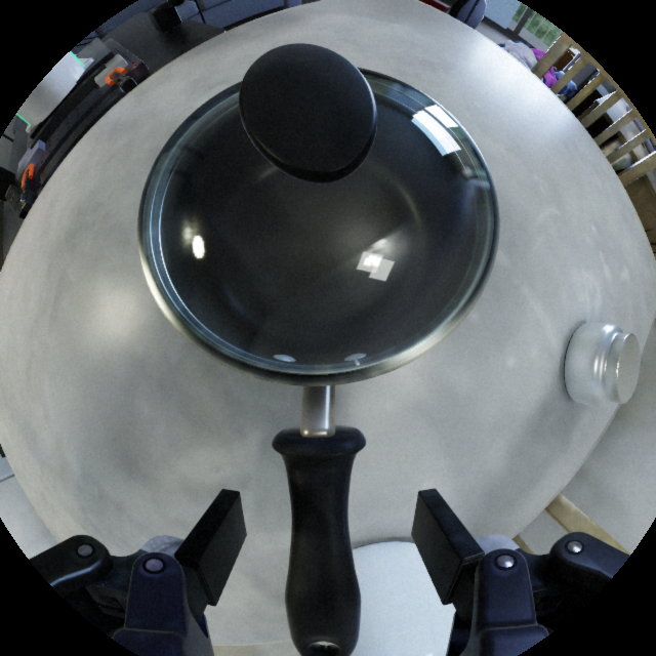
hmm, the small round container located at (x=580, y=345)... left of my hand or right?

I'm going with right.

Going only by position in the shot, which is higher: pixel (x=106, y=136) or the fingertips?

In the shot, pixel (x=106, y=136) appears higher than the fingertips.

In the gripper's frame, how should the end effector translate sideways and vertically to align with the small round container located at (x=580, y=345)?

It's 22.7 cm to the right and 5.4 cm up.

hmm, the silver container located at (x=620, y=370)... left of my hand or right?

I'm going with right.

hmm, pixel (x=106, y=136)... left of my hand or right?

I'm going with left.

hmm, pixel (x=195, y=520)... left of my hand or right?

I'm going with left.

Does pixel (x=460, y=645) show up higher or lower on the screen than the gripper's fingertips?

Pixel (x=460, y=645) is lower in the shot.

